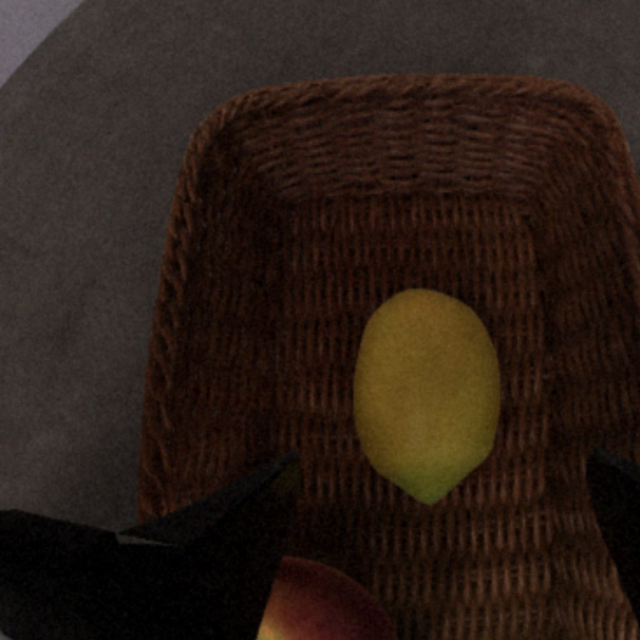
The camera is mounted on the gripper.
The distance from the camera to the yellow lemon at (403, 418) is 15.3 centimetres.
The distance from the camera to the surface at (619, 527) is 9.3 centimetres.
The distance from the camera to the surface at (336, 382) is 21.5 centimetres.
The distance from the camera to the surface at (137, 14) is 37.7 centimetres.
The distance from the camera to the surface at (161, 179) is 29.8 centimetres.
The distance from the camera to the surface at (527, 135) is 20.3 centimetres.
